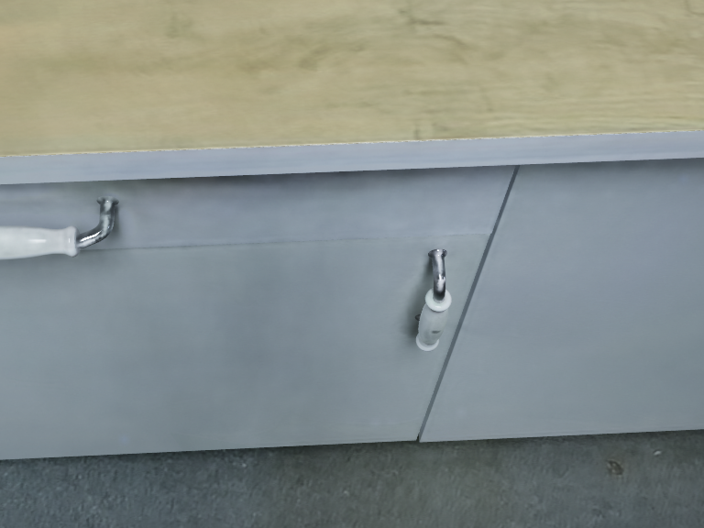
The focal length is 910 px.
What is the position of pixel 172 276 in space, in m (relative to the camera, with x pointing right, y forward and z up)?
(-0.129, 0.653, -0.009)

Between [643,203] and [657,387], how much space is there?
0.473m

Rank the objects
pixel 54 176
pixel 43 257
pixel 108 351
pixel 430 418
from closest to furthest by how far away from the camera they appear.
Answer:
pixel 54 176 < pixel 43 257 < pixel 108 351 < pixel 430 418

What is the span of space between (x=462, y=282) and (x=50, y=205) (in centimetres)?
30.7

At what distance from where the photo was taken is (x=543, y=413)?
108.1 cm

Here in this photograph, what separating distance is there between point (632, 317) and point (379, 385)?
10.91 inches

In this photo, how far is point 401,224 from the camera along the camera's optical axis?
58.9cm

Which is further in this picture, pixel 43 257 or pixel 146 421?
pixel 146 421

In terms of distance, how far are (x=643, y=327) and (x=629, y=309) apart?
56mm

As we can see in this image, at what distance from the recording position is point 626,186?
0.561m

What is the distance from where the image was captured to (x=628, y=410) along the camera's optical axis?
3.562 ft

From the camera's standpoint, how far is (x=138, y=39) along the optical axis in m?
0.478

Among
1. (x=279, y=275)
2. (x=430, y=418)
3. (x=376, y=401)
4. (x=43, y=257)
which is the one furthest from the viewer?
(x=430, y=418)

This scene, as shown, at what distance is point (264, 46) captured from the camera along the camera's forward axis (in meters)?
0.477

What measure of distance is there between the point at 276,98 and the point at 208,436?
2.382 ft

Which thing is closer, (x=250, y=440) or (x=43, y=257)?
(x=43, y=257)

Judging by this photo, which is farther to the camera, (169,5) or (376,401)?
(376,401)

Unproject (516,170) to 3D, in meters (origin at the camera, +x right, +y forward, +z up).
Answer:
(0.098, 0.540, 0.056)

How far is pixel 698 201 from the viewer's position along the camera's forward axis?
58.5cm

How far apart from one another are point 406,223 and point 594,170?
122 mm

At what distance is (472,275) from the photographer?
679 mm

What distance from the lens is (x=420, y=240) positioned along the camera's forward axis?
0.618m

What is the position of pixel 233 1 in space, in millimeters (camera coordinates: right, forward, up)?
(-64, 489, 141)
